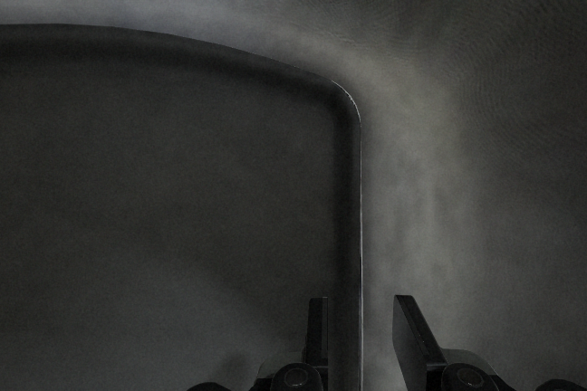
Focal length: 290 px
**Question:** Report the horizontal and vertical correction that brings the gripper in line with pixel x=81, y=274.
**Answer:** Needs 13.7 cm to the left and 0.2 cm up to point at pixel x=81, y=274.

**Question:** In the wrist view, how should the gripper be shifted to sit in line with pixel x=149, y=123?
**Answer:** 9.8 cm to the left and 7.7 cm up, roughly.

**Question:** Tell me if pixel x=71, y=158 is further right than the fingers. Reply YES or NO.
**Answer:** NO

**Question:** Looking at the wrist feed, should the fingers be moved up or down to point at pixel x=71, y=158?
**Answer:** Camera frame says up.

**Question:** How far forward until the jaws are level with pixel x=71, y=158?
**Answer:** Roughly 3.6 cm.

